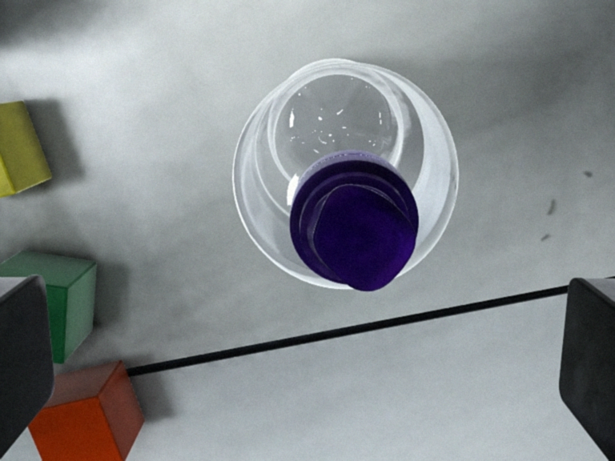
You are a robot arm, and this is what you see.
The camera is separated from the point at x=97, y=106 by thirty-eight centimetres.
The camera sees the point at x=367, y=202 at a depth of fourteen centimetres.
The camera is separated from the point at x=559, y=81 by thirty-seven centimetres.
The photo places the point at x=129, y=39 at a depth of thirty-seven centimetres.
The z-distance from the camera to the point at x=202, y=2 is thirty-six centimetres.
